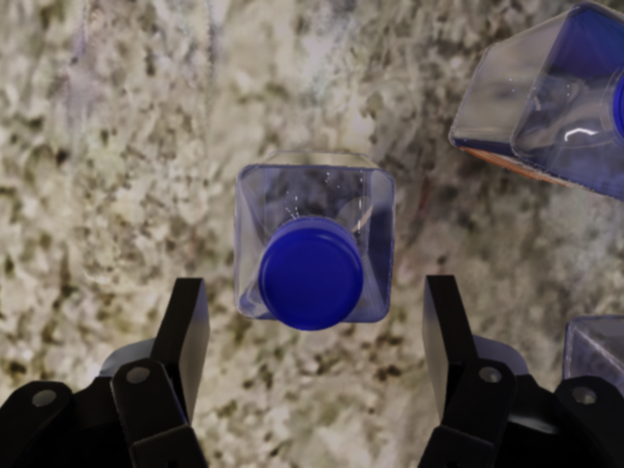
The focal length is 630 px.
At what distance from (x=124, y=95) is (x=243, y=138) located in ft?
0.231

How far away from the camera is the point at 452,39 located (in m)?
0.345

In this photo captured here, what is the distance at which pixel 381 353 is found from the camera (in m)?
0.378

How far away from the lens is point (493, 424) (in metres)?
0.122

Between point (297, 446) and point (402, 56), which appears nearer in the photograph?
point (402, 56)

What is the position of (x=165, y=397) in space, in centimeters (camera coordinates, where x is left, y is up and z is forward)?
(3.0, -3.4, 13.1)

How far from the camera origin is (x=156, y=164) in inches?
14.21

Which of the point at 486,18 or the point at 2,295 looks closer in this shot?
the point at 486,18

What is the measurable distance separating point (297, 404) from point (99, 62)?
0.231 meters

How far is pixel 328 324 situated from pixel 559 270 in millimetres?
232

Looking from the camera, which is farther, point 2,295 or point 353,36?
point 2,295

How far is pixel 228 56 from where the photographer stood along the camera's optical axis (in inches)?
13.77

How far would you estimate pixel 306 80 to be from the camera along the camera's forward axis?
0.351 meters

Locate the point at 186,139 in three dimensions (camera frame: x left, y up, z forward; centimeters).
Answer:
(7.1, 5.4, 35.8)

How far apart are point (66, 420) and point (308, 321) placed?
2.86 inches

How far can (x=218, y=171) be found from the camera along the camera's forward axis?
0.361m

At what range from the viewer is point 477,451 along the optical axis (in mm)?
112
